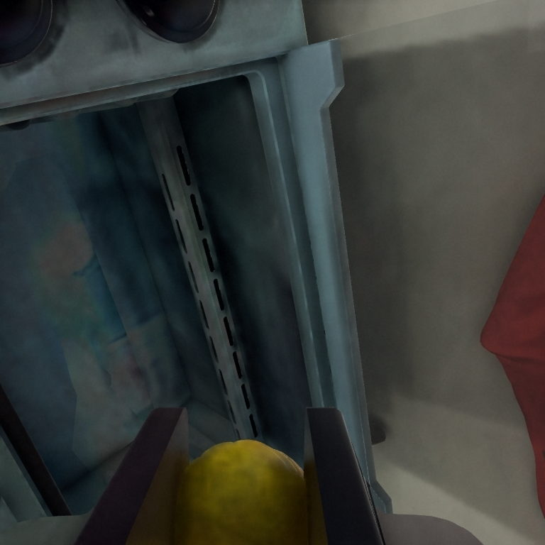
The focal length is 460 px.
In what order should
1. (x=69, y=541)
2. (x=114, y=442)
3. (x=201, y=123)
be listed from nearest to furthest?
1. (x=69, y=541)
2. (x=201, y=123)
3. (x=114, y=442)

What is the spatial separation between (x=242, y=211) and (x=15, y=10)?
132 millimetres

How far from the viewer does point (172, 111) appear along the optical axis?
0.724ft

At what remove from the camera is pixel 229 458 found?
0.244ft

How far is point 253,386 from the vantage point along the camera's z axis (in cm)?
30.0

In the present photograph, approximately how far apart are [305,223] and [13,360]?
8.11 inches

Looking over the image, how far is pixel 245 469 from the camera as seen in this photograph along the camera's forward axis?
0.072 metres

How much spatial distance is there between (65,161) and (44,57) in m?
0.182

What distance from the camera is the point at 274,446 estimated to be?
316mm

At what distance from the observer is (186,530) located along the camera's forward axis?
71 millimetres

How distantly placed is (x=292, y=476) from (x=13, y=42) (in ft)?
0.379

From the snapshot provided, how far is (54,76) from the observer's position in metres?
0.121

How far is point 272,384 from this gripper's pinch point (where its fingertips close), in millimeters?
196

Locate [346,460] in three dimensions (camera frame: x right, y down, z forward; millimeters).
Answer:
(10, 27, 65)

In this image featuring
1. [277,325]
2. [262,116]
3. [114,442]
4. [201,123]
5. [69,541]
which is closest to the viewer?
[69,541]

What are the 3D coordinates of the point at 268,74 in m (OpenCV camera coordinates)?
(-0.002, -0.078, 0.182)

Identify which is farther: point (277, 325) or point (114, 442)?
point (114, 442)

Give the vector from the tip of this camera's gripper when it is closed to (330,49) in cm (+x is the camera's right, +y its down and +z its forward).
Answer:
(2.5, -11.3, 7.4)

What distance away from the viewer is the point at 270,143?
19.3cm

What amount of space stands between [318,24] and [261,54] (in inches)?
2.48

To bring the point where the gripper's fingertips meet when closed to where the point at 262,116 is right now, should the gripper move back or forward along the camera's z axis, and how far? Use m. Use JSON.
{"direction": "forward", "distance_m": 0.103}

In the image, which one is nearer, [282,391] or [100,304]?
[282,391]

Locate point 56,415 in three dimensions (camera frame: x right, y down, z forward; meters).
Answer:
(-0.146, 0.097, 0.310)

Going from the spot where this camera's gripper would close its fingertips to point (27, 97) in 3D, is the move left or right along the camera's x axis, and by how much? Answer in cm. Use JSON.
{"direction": "left", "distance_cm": 5.8}

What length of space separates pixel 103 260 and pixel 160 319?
67 mm

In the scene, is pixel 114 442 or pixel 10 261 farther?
pixel 114 442

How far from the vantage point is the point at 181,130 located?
22.6 centimetres
